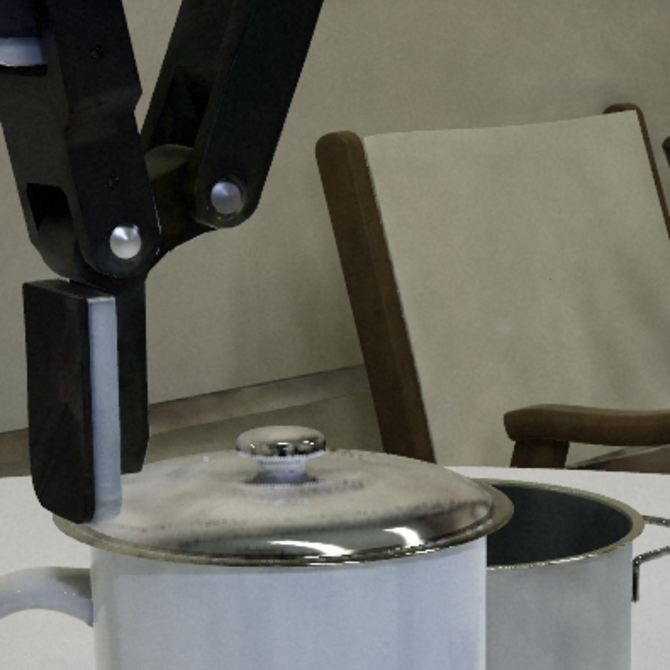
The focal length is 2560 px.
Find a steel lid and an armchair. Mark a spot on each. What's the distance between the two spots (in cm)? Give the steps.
Steel lid: pixel (256, 508), depth ≈ 50.3 cm
Armchair: pixel (592, 331), depth ≈ 221.8 cm
Gap in the image plane ≈ 38.2 cm
Depth gap = 221.8 − 50.3 = 171.5 cm
Straight-line distance = √(gap in the image plane² + depth gap²) = √(38.2² + 171.5²) = 175.7 cm
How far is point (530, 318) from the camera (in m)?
2.152
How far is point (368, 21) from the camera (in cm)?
211.2
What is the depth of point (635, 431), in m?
1.818
